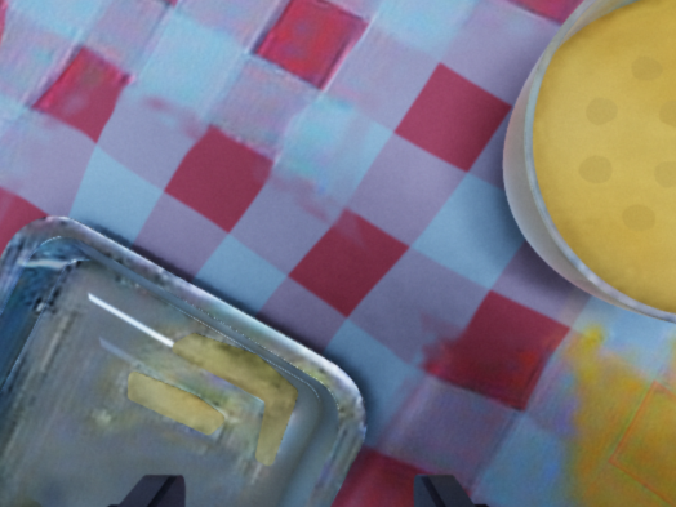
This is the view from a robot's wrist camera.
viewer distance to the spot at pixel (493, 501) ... 0.164 meters
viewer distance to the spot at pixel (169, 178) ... 0.177 meters
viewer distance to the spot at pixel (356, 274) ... 0.172 meters
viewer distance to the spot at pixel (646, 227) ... 0.125 meters
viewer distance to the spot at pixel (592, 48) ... 0.133 meters
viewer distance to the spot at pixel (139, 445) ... 0.167 meters
